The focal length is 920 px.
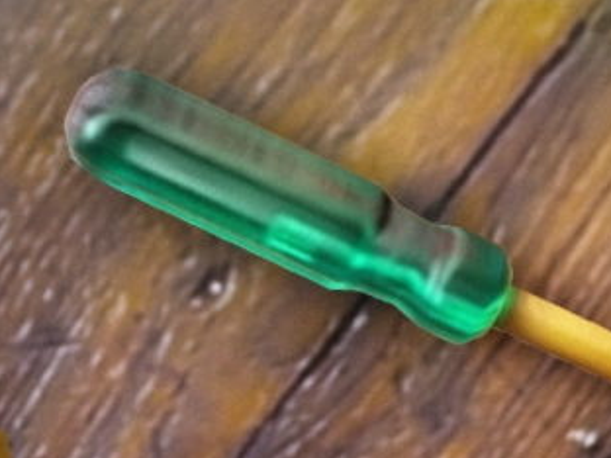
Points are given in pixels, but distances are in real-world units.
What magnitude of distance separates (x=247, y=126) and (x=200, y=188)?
0.013 meters

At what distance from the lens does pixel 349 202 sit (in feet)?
0.459

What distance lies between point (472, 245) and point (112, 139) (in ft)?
0.187

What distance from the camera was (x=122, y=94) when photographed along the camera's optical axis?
14.0 centimetres

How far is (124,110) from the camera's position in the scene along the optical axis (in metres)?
0.140

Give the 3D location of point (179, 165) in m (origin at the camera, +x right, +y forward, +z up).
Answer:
(-0.019, 0.140, 0.010)

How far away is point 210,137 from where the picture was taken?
0.140 meters

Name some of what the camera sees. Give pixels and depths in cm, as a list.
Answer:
- green handled screwdriver [375,257]: 14.0 cm

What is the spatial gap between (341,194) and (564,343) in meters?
0.043

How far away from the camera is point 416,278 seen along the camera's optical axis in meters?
0.141

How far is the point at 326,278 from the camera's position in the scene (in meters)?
0.145

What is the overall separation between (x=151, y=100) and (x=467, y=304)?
57 millimetres

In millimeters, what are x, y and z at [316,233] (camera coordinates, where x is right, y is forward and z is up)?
(2, 140, -1)

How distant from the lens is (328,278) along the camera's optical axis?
0.144 m

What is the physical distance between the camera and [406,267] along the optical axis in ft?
0.461
